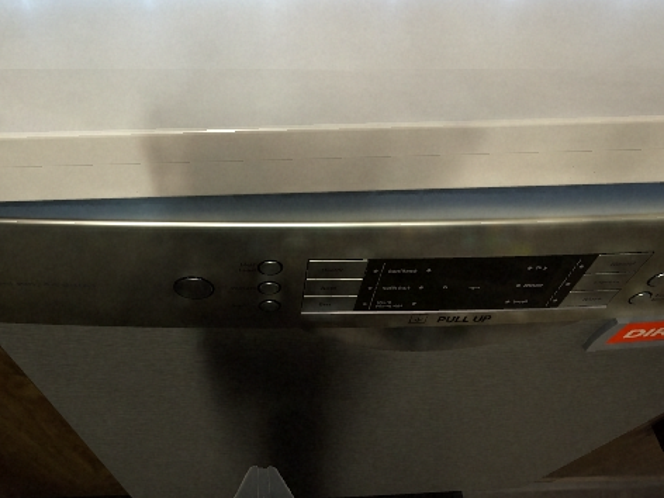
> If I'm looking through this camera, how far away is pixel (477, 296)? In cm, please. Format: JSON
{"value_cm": 30.6}
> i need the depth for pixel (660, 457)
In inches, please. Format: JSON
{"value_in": 31.3}
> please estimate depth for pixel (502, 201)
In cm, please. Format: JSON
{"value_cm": 26.5}
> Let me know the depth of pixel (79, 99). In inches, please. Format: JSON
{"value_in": 8.2}
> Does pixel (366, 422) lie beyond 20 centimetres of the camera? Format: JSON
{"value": true}
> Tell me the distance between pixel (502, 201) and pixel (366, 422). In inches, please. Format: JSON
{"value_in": 11.5}
